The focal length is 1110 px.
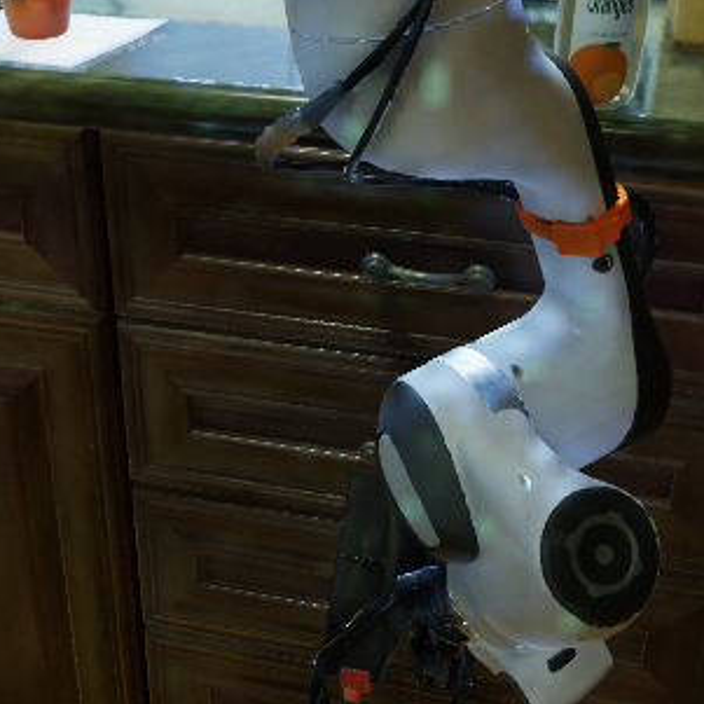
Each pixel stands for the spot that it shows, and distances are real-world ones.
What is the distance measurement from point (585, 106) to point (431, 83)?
11.4cm

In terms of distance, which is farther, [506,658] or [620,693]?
[620,693]

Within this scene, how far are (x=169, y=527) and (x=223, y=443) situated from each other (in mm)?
113

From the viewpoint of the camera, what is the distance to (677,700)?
37.74 inches

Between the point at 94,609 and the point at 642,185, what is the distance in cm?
65.4

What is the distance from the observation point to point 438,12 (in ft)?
1.532

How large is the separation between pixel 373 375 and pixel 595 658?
27.5 cm

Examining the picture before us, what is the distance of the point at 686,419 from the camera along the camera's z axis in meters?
0.828

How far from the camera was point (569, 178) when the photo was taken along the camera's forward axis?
56.7cm

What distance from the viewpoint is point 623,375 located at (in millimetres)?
635

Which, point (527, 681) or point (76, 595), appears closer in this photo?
point (527, 681)

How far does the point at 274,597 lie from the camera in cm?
101.1

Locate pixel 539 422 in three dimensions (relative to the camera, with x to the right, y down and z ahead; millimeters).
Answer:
(103, 39, 616)

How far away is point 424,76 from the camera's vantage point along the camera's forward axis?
480 millimetres

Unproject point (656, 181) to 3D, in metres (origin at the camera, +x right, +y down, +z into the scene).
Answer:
(0.208, -0.117, 0.754)

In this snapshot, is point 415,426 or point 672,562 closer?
point 415,426

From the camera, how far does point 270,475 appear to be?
0.944 m

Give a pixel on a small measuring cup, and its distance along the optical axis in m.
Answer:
(43, 10), 0.857 m
